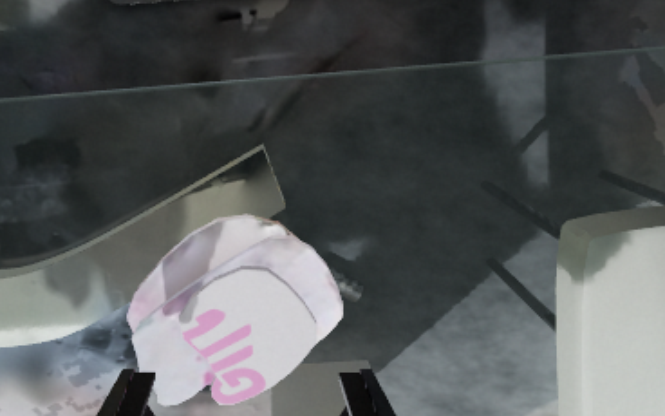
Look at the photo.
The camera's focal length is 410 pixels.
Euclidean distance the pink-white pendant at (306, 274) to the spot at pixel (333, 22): 794 mm
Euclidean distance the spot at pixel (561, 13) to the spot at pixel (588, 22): 64 mm
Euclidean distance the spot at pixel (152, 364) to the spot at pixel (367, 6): 845 mm
